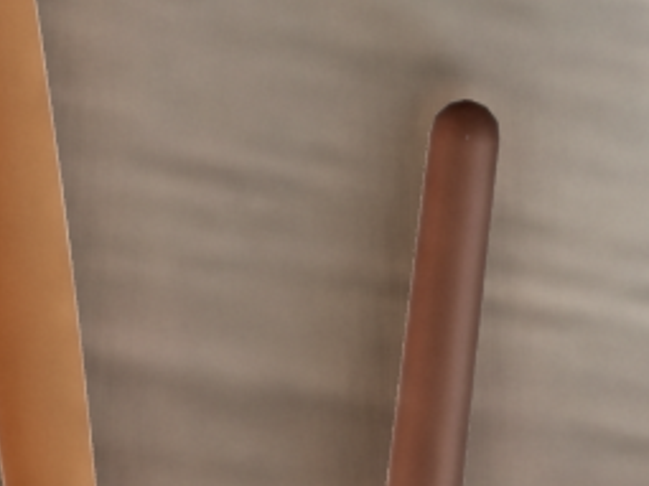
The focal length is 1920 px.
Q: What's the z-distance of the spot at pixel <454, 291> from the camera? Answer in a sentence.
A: Along the camera's viewing axis, the spot at pixel <454, 291> is 12.9 centimetres out.
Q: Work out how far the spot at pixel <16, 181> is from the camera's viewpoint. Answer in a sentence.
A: In camera coordinates, the spot at pixel <16, 181> has a depth of 12.1 centimetres.
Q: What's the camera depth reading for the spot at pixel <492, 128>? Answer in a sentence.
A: The camera is separated from the spot at pixel <492, 128> by 12.6 centimetres.
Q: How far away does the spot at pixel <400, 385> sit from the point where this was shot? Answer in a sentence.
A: The camera's distance to the spot at pixel <400, 385> comes out to 13.4 centimetres.
